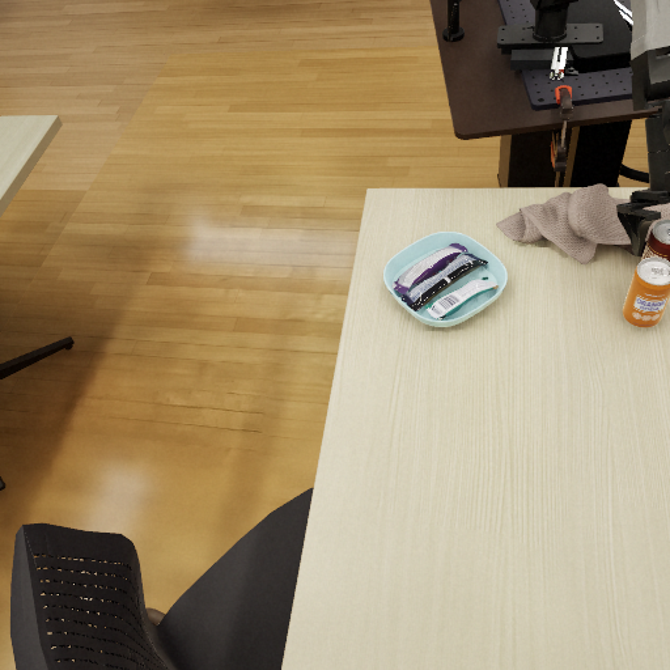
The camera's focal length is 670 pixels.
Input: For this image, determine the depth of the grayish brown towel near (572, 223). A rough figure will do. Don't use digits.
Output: One hundred thirteen centimetres
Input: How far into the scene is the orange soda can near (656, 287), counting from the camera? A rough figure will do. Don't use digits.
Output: Ninety-six centimetres
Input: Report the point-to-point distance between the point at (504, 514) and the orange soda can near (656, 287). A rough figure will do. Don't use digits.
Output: Thirty-nine centimetres
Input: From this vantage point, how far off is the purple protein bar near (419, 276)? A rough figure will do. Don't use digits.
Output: One hundred thirteen centimetres
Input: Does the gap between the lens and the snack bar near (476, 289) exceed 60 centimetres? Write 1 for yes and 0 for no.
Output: 1
